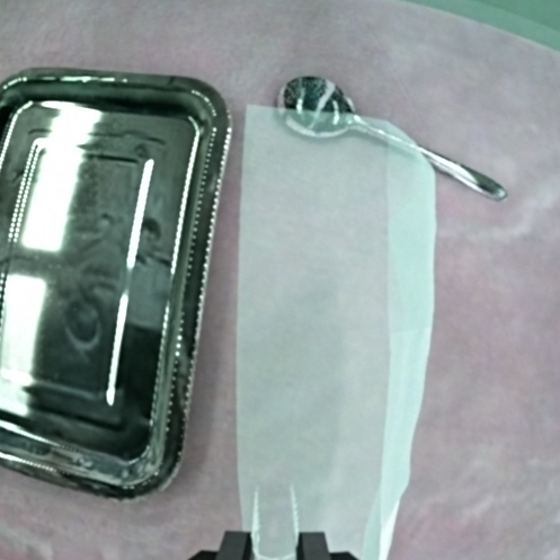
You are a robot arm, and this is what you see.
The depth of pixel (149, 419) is 24.3 cm.
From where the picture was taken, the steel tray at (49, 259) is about 25.1 cm away.
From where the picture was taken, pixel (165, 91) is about 24.8 cm away.
